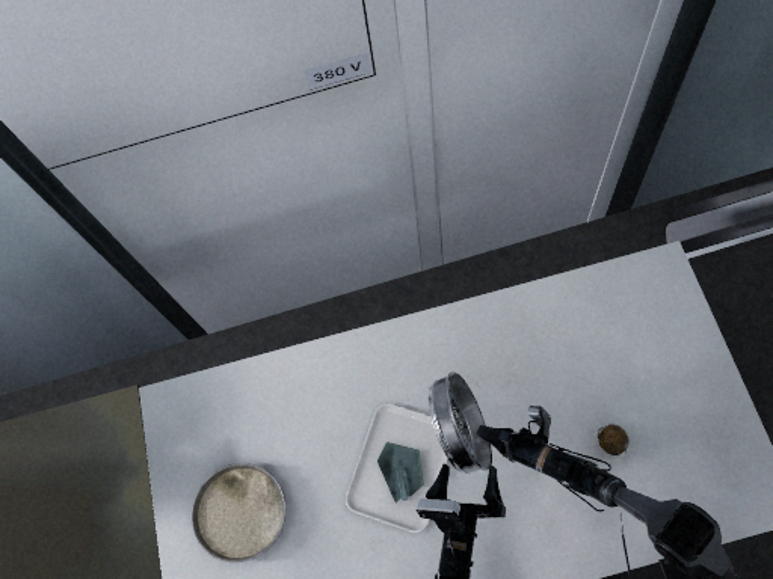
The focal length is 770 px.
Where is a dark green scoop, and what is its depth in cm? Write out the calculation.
Pixel: (394, 469)
Edge pixels: (396, 444), (404, 500)
Size in pixels = √((404 − 396)² + (500 − 444)²) = 57 px
True size ≈ 12.7 cm
Depth = focal length × true size / size in pixels = 770 × 12.7 / 57 = 171.6 cm
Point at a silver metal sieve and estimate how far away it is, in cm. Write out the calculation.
Pixel: (452, 438)
Edge pixels: (440, 378), (477, 470)
Size in pixels = √((477 − 440)² + (470 − 378)²) = 99 px
True size ≈ 19.2 cm
Depth = focal length × true size / size in pixels = 770 × 19.2 / 99 = 149.3 cm
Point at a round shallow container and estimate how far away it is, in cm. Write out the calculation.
Pixel: (227, 526)
Edge pixels: (239, 463), (239, 562)
Size in pixels = 562 − 463 = 99 px
True size ≈ 21.5 cm
Depth = focal length × true size / size in pixels = 770 × 21.5 / 99 = 167.2 cm
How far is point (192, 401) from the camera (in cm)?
186.5
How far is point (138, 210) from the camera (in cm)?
194.2
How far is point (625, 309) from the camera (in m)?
1.858
